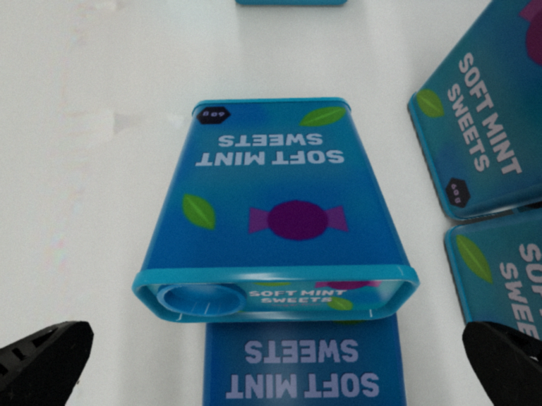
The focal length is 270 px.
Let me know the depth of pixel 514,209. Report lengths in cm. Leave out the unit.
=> 15.2
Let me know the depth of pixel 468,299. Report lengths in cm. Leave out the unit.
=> 13.7
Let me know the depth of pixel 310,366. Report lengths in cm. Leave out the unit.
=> 10.5
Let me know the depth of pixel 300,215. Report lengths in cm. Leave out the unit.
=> 8.8
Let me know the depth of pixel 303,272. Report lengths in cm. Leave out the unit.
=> 7.3
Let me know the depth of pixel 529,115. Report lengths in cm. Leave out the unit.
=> 9.9
